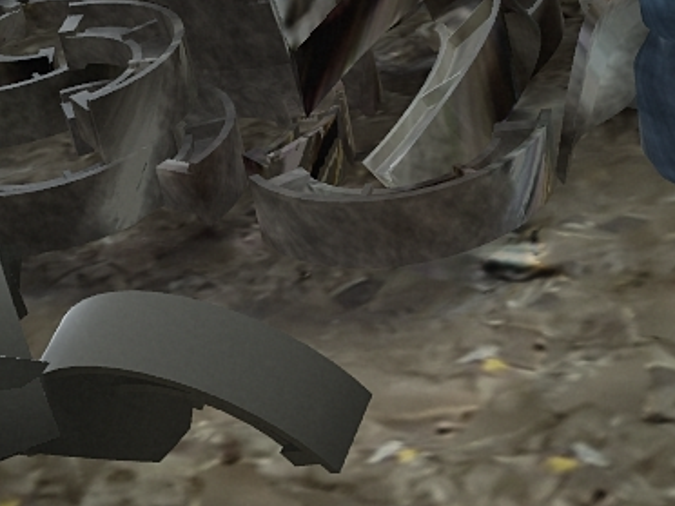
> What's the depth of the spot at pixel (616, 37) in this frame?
Approximately 69.8 cm
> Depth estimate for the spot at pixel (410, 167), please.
Approximately 67.7 cm
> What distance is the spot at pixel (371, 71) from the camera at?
Approximately 77.2 cm
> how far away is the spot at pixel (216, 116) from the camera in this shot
Approximately 75.8 cm
